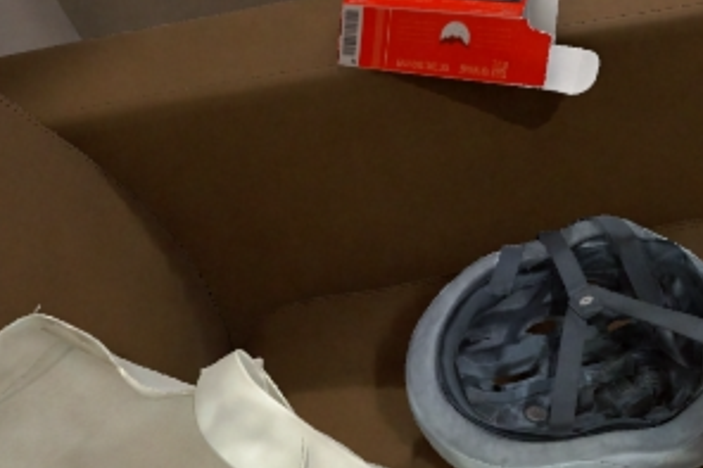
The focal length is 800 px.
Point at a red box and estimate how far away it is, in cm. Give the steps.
Location: (385, 34)
Opposite edges: (342, 8), (555, 35)
Span in the image = √((555 − 342)² + (35 − 8)²) = 215 px
Actual span ≈ 15.0 cm
Distance from the camera = focal length × actual span / span in the image = 800 × 15.0 / 215 = 55.8 cm
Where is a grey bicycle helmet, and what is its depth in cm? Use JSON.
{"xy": [661, 393], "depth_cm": 60.7}
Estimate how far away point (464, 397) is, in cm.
54.8
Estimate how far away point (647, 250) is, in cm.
59.3
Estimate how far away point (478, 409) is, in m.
0.592
